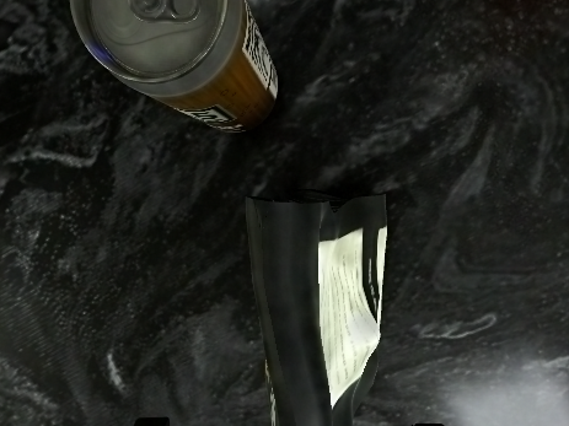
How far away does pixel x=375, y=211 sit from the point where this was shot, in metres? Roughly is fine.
About 0.16 m.
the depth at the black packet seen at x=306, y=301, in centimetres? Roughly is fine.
8 cm, roughly.
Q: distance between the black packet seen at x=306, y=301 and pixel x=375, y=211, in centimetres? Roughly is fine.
Just about 10 cm.
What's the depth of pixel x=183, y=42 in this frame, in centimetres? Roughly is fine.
About 10 cm from the camera.
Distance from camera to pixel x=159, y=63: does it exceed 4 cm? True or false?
true
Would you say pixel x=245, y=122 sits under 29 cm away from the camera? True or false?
true
